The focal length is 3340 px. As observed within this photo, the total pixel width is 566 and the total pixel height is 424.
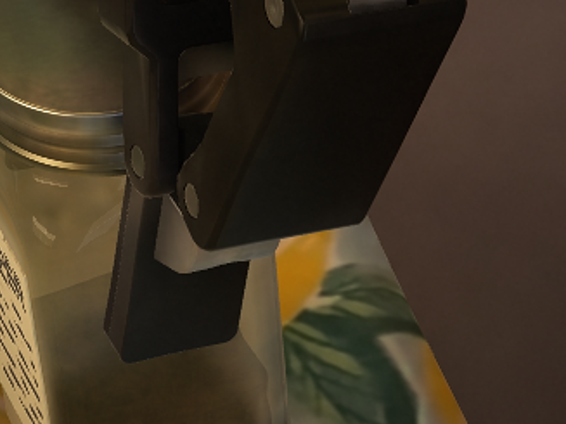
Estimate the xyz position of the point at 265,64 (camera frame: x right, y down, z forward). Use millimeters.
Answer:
(-2, -20, 463)

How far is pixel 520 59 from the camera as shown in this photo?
187.2 cm

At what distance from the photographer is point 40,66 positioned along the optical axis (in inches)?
20.63

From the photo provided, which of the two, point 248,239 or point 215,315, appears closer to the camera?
point 248,239

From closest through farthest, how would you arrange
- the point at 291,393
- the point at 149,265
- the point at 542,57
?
the point at 149,265, the point at 291,393, the point at 542,57

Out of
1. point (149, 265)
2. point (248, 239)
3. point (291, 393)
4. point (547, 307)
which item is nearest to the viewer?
point (248, 239)

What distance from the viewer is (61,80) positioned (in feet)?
1.711

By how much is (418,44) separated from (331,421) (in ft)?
0.572

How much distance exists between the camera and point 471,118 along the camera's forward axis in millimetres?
1837

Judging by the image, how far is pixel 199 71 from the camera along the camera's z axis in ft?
1.689

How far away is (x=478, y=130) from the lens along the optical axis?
182.9 centimetres

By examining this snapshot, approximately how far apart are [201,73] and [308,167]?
40mm

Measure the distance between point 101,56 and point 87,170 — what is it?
0.71 inches

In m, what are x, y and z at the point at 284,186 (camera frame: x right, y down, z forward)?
(0.000, -0.004, 0.485)

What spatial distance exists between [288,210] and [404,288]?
1.252m

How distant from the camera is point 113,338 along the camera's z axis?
54.0 centimetres

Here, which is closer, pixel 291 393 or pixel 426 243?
pixel 291 393

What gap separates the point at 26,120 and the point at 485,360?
46.83 inches

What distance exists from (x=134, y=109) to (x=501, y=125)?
1331 millimetres

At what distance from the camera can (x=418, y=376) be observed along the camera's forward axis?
63.9 cm

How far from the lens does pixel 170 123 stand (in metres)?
0.504

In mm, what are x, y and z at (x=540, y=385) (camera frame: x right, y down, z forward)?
(130, 87, 1683)

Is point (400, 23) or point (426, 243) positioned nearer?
point (400, 23)
